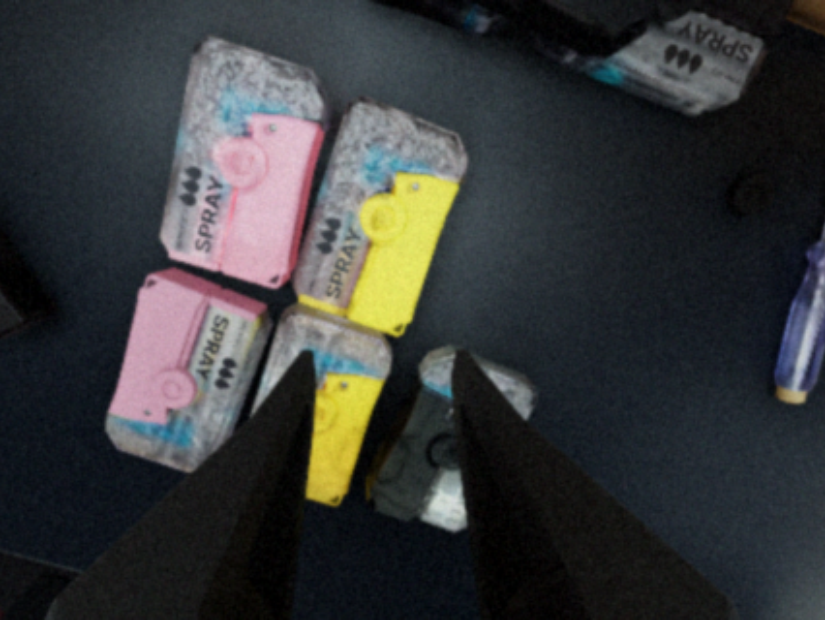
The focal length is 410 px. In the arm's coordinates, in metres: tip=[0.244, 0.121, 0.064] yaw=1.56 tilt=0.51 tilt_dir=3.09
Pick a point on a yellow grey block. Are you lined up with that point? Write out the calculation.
Yellow grey block: pixel (376, 262)
Going straight down, the gripper lands at: (378, 312)
Gap right in the picture ≈ -0.001 m
Gap up in the picture ≈ 0.023 m
Picture right, in the arm's axes = (cos(yaw), sin(yaw)) = (cos(1.56), sin(1.56)) = (0.011, 1.000)
Picture up, in the arm's axes = (-sin(yaw), cos(yaw)) = (-1.000, 0.011)
Move = gap right · picture right + gap up · picture up = -0.001 · (0.011, 1.000) + 0.023 · (-1.000, 0.011) = (-0.023, -0.001) m
Goal = tip + move = (0.244, 0.121) + (-0.023, -0.001) = (0.221, 0.120) m
Length of the move = √((-0.023)² + (-0.001)²) = 0.023 m
Lined up (within 0.02 m)? 0.023 ≥ 0.02, so no
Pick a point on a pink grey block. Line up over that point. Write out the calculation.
Pink grey block: pixel (223, 173)
Going straight down, the gripper lands at: (378, 312)
Gap right in the picture ≈ -0.064 m
Gap up in the picture ≈ 0.060 m
Picture right, in the arm's axes = (cos(yaw), sin(yaw)) = (cos(1.56), sin(1.56)) = (0.011, 1.000)
Picture up, in the arm's axes = (-sin(yaw), cos(yaw)) = (-1.000, 0.011)
Move = gap right · picture right + gap up · picture up = -0.064 · (0.011, 1.000) + 0.060 · (-1.000, 0.011) = (-0.061, -0.063) m
Goal = tip + move = (0.244, 0.121) + (-0.061, -0.063) = (0.183, 0.058) m
Length of the move = √((-0.061)² + (-0.063)²) = 0.088 m
Already lined up (within 0.02 m)? 0.088 ≥ 0.02, so no
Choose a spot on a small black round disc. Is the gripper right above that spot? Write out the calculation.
Small black round disc: pixel (738, 198)
Going straight down, the gripper lands at: (378, 312)
Gap right in the picture ≈ 0.173 m
Gap up in the picture ≈ 0.051 m
Picture right, in the arm's axes = (cos(yaw), sin(yaw)) = (cos(1.56), sin(1.56)) = (0.011, 1.000)
Picture up, in the arm's axes = (-sin(yaw), cos(yaw)) = (-1.000, 0.011)
Move = gap right · picture right + gap up · picture up = 0.173 · (0.011, 1.000) + 0.051 · (-1.000, 0.011) = (-0.049, 0.174) m
Goal = tip + move = (0.244, 0.121) + (-0.049, 0.174) = (0.195, 0.295) m
Length of the move = √((-0.049)² + 0.174²) = 0.181 m
Lined up (within 0.02 m)? 0.181 ≥ 0.02, so no
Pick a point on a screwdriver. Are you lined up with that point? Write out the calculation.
Screwdriver: pixel (822, 276)
Going straight down, the gripper lands at: (378, 312)
Gap right in the picture ≈ 0.217 m
Gap up in the picture ≈ 0.014 m
Picture right, in the arm's axes = (cos(yaw), sin(yaw)) = (cos(1.56), sin(1.56)) = (0.011, 1.000)
Picture up, in the arm's axes = (-sin(yaw), cos(yaw)) = (-1.000, 0.011)
Move = gap right · picture right + gap up · picture up = 0.217 · (0.011, 1.000) + 0.014 · (-1.000, 0.011) = (-0.012, 0.217) m
Goal = tip + move = (0.244, 0.121) + (-0.012, 0.217) = (0.232, 0.338) m
Length of the move = √((-0.012)² + 0.217²) = 0.217 m
Lined up (within 0.02 m)? 0.217 ≥ 0.02, so no
